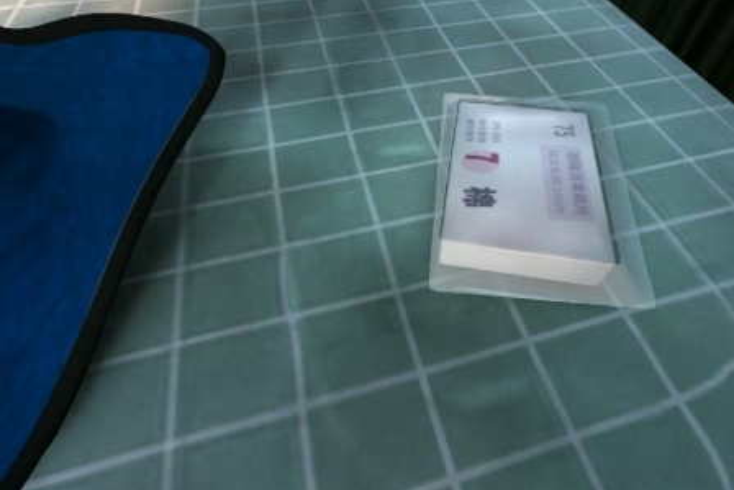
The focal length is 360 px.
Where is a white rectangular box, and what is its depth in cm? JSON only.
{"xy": [520, 199], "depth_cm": 16.5}
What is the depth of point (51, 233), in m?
0.15
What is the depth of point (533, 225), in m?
0.16
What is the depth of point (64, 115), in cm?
19.7
